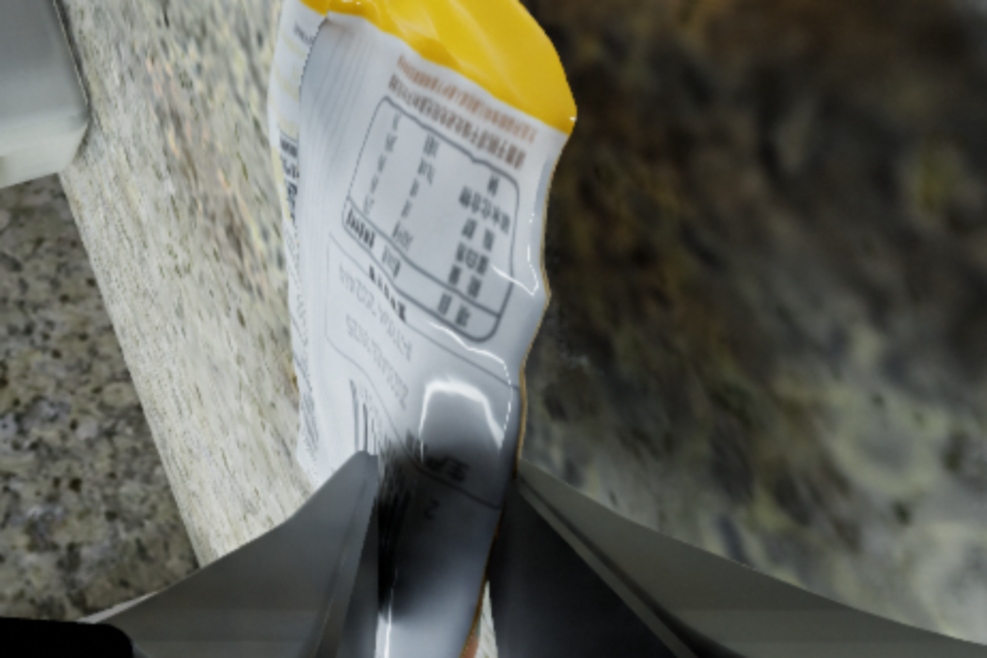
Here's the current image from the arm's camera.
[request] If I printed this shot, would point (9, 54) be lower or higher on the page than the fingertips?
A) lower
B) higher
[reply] B
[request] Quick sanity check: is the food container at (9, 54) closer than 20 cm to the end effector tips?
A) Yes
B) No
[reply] B
